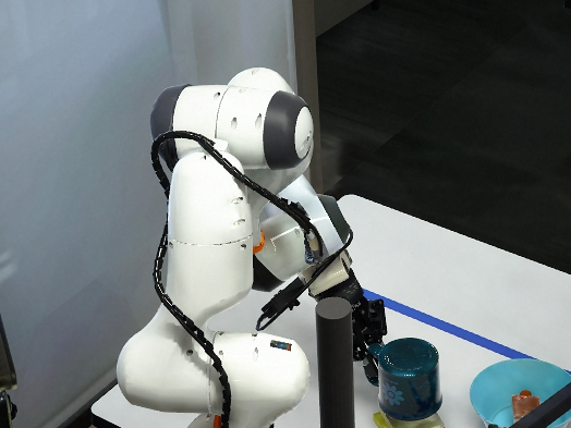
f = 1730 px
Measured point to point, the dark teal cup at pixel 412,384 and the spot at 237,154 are 0.63 m apart.
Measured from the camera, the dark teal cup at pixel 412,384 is 2.70 m away.
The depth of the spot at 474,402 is 2.76 m.
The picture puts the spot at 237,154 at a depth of 2.24 m.
